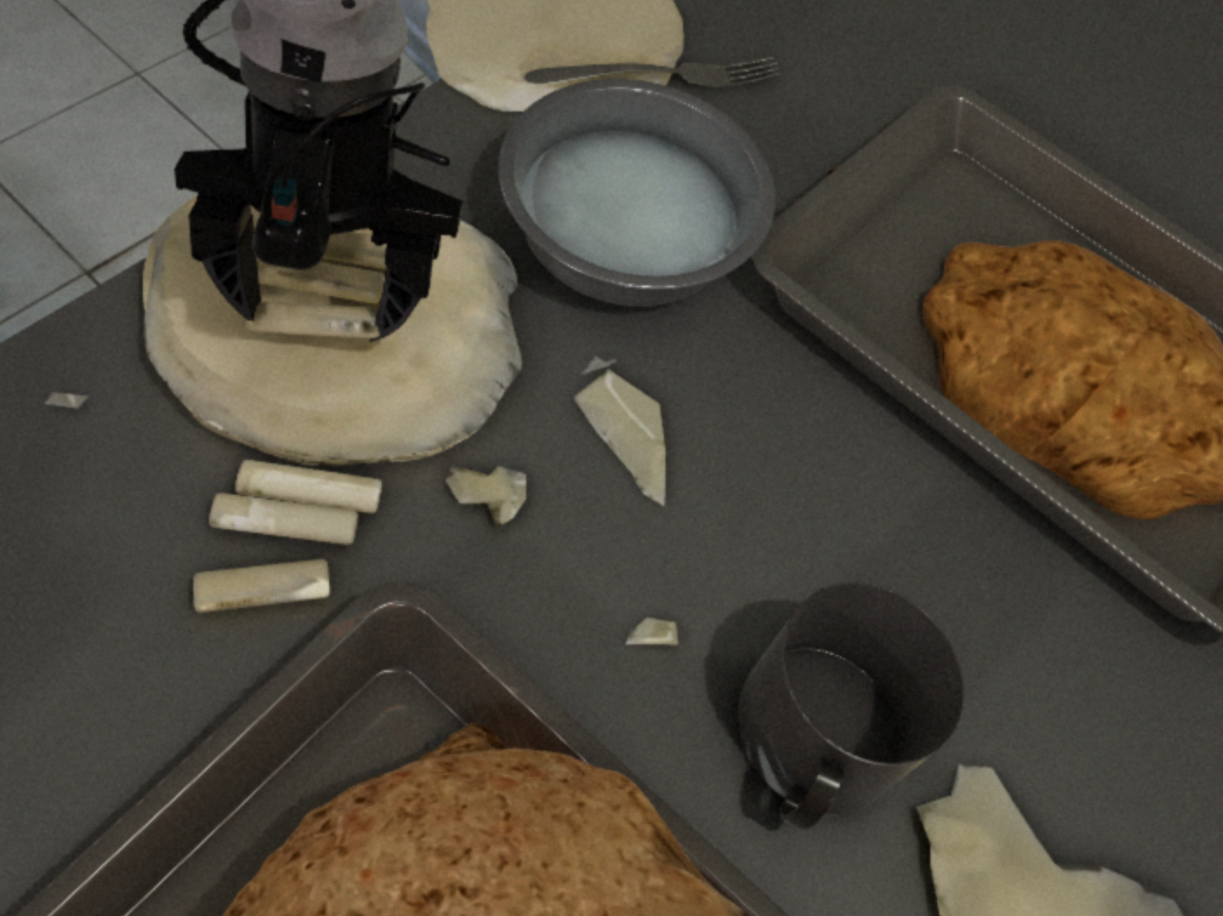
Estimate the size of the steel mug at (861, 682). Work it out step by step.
Physical span ≈ 12.3 cm
Edges: (754, 767), (936, 623)
Apparent span = √((936 − 754)² + (767 − 623)²) = 232 px
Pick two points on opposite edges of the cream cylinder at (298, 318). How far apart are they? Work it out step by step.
Physical span ≈ 7.1 cm
Edges: (254, 316), (374, 323)
Apparent span = √((374 − 254)² + (323 − 316)²) = 120 px
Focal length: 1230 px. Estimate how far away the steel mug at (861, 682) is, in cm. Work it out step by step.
Depth = focal length × physical span / apparent span = 1230 × 12.3 / 232 = 65.2 cm
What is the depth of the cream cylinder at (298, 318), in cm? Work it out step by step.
Depth = focal length × physical span / apparent span = 1230 × 7.1 / 120 = 72.8 cm
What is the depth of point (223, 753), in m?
0.583
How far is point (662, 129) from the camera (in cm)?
88.7
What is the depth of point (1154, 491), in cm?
78.2
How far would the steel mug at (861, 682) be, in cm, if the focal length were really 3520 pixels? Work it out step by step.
Depth = focal length × physical span / apparent span = 3520 × 12.3 / 232 = 186.6 cm
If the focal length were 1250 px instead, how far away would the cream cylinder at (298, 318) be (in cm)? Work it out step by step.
Depth = focal length × physical span / apparent span = 1250 × 7.1 / 120 = 74.0 cm
